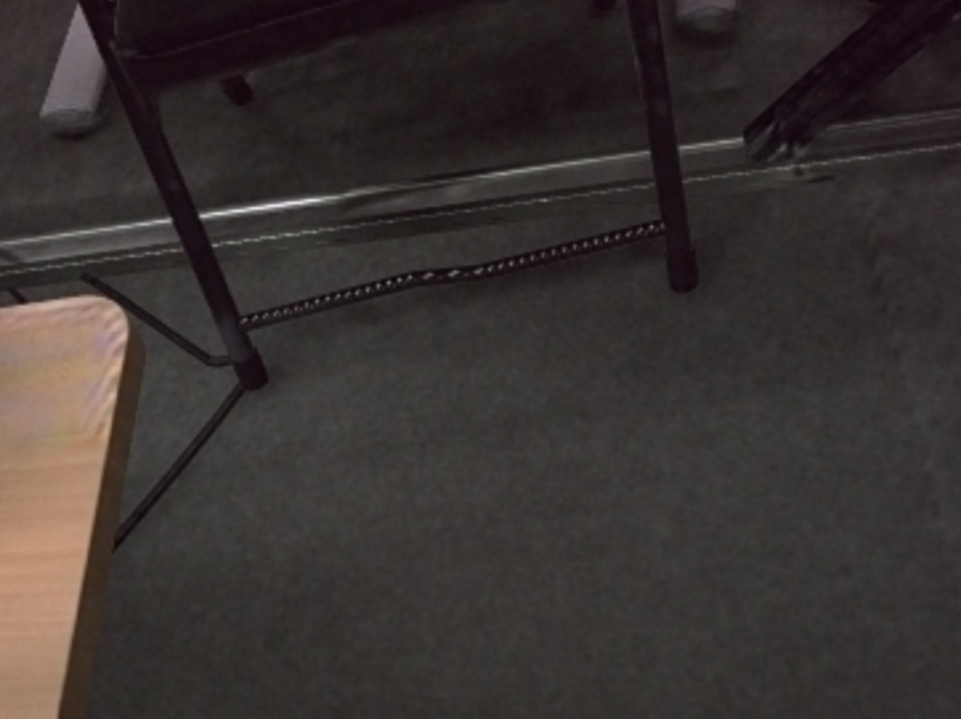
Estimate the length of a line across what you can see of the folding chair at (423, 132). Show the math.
Actual span ~ 43.9 cm
Opposite edges: (151, 174), (671, 95)
Span in the image = sqrt((671 - 151)**2 + (174 - 95)**2) = 526 px
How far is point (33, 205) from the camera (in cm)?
152.2
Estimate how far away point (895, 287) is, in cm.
119.0
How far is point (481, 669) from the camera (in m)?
1.06
